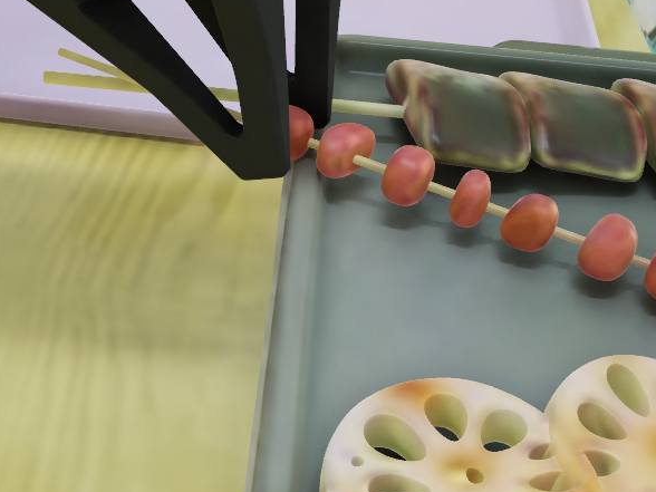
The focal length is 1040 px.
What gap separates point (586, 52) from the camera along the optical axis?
1.162 ft

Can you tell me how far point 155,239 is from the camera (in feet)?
1.23

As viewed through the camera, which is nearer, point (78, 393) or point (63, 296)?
point (78, 393)

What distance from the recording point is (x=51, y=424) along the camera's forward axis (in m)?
0.30

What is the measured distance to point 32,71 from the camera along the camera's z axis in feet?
1.49

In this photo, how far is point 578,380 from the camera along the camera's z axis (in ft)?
0.68

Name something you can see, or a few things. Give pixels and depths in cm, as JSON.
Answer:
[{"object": "dark chunk skewer", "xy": [544, 108], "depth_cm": 29.8}]

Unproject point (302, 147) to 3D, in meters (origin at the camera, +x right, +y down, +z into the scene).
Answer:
(-0.007, -0.026, 0.280)

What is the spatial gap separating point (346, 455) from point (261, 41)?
0.318 feet

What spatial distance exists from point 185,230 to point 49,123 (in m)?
0.09

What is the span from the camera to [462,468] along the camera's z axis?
19.1cm

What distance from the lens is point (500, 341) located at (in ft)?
0.80

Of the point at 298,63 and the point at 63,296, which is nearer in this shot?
the point at 298,63

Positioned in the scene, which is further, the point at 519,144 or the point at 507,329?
the point at 519,144

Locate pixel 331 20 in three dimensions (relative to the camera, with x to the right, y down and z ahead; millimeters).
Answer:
(1, -58, 270)

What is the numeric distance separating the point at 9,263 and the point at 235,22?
6.37 inches

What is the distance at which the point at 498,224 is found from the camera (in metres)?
0.28

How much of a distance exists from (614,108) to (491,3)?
0.26 meters
